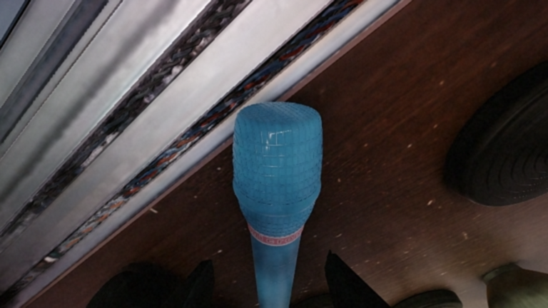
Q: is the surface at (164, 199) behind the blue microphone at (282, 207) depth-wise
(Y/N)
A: Y
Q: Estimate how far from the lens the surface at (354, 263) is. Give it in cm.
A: 18.7 cm
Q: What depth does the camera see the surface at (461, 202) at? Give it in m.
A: 0.154 m
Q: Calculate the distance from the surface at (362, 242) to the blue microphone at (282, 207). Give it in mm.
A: 148 mm
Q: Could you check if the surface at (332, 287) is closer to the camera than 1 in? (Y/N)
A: N
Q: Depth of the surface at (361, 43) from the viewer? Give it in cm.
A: 8.5 cm
